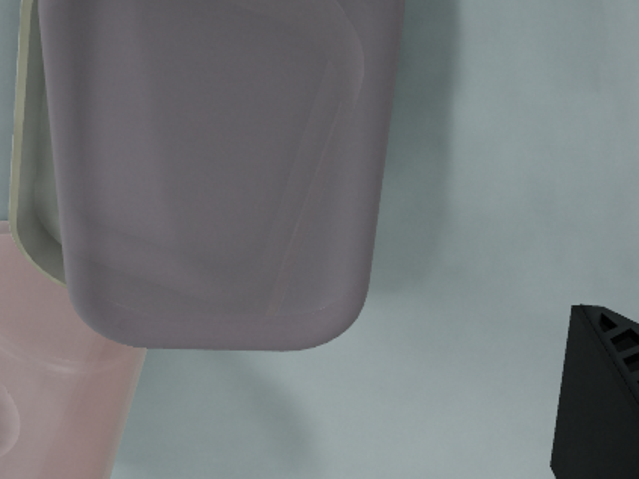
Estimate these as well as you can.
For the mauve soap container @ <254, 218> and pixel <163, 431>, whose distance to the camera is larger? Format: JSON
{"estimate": "pixel <163, 431>"}
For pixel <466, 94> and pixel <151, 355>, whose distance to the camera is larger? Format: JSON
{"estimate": "pixel <151, 355>"}
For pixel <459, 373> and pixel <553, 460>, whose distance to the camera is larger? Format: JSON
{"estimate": "pixel <459, 373>"}
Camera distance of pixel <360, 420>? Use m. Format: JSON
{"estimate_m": 0.312}
